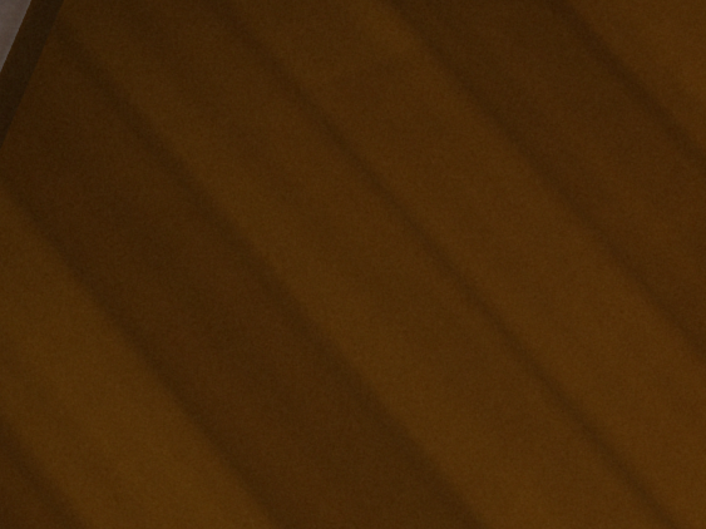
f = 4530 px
The point at (x=42, y=20) lies at roughly 131 centimeters from the camera.
Along the camera's viewing axis, the point at (x=19, y=40) is 126 centimeters out.
The distance between the lens and the point at (x=6, y=128) is 132 centimeters.
Relative to the camera, the point at (x=18, y=60) sits at a depth of 128 centimeters.
The depth of the point at (x=33, y=19) is 128 centimeters.
